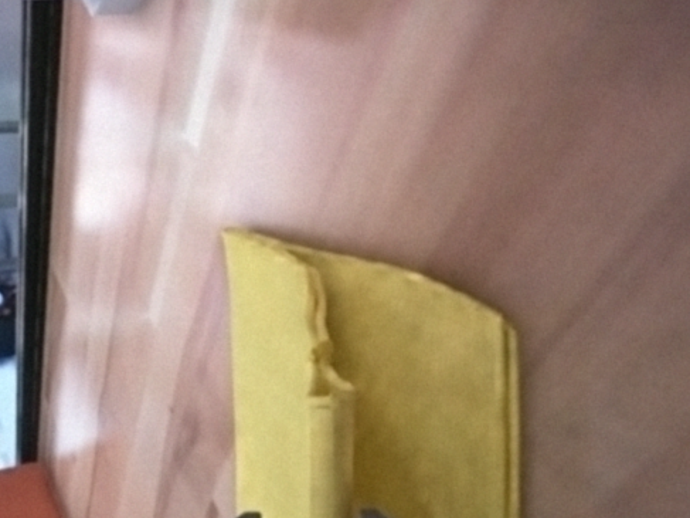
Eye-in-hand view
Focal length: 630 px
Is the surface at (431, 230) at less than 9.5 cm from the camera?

No.

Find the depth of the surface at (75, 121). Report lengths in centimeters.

39.7 cm.

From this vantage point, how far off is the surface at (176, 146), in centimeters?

29.3 cm.

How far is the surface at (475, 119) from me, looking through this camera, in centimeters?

16.3 cm.

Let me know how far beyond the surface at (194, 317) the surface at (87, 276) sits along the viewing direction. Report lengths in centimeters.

12.4 cm.

